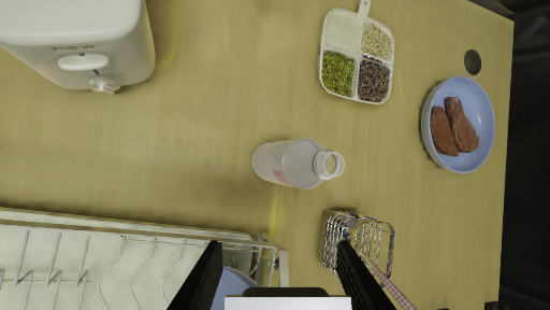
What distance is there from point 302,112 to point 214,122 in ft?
0.52

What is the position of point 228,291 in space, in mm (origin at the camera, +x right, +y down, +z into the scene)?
(-60, 175, 344)

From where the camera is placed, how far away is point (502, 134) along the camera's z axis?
68.0cm

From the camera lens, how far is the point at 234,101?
0.43 meters

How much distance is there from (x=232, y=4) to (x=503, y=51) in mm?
699

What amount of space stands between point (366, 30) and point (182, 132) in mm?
388

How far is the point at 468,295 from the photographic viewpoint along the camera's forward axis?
0.63 metres

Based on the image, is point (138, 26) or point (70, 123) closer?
point (138, 26)

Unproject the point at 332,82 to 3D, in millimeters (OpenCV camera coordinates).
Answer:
(105, -132, 488)

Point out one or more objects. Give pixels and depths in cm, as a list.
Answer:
- bottle (283,165): 31.5 cm
- blue plate (454,86): 60.8 cm
- brown steak (460,122): 59.0 cm
- white dish rack (272,261): 36.8 cm
- metal wire basket (326,233): 47.9 cm

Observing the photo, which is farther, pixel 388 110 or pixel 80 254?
pixel 388 110

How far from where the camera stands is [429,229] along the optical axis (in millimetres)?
587

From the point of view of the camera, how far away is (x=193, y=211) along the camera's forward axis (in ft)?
1.35

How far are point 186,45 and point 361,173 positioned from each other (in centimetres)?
38.4

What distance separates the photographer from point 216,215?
42.3 centimetres

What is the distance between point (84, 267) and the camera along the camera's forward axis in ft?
1.15

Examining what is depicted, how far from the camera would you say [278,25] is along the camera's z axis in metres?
0.46

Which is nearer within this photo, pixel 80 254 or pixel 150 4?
pixel 80 254
